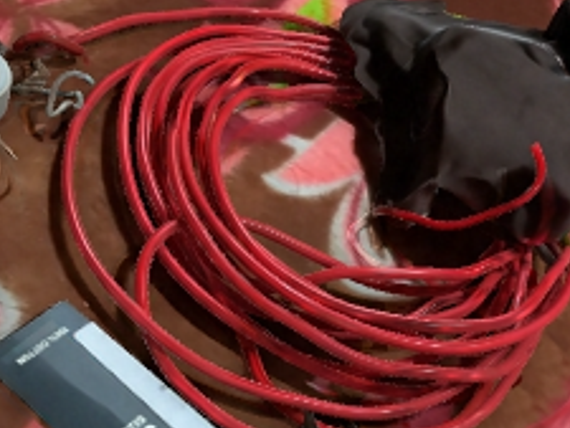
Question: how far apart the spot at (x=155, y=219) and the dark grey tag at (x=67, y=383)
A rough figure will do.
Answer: 3 in

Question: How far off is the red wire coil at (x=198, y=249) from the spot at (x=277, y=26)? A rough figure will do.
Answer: 7 in

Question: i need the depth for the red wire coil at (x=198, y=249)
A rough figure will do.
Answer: 17 in

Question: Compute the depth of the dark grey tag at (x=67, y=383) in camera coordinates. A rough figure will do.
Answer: 16 in

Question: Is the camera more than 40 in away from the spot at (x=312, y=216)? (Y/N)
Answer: N

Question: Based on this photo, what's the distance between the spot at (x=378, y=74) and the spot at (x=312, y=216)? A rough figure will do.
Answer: 3 in

